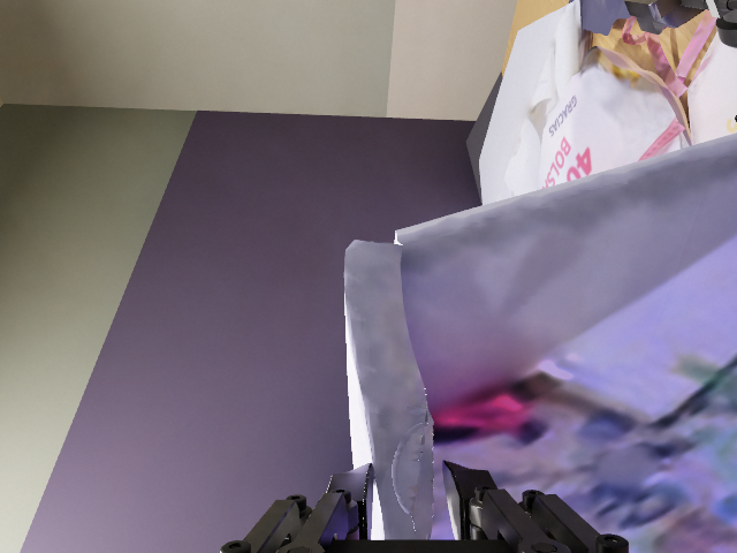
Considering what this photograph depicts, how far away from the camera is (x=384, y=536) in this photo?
214 mm

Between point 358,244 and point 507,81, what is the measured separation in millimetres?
1162

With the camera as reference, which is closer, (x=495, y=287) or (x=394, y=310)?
(x=394, y=310)

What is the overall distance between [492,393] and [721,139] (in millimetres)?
154

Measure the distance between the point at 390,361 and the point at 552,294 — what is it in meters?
0.086

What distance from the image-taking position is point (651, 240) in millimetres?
246

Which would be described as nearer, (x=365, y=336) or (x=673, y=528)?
(x=365, y=336)

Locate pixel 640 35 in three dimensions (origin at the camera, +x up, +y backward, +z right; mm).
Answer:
(343, -797, 387)

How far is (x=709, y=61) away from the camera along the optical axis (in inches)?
25.40

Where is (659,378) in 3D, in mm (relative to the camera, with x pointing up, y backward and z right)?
(-51, -279, 145)

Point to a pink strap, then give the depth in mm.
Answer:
(659, 58), 726 mm

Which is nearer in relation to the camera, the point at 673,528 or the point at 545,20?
the point at 673,528

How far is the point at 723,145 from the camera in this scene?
0.239 meters

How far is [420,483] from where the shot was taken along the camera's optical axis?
0.220m

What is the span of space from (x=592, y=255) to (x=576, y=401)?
0.263 ft

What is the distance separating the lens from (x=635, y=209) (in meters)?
0.241

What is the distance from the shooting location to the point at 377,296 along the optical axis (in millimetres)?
233

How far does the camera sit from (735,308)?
0.854ft
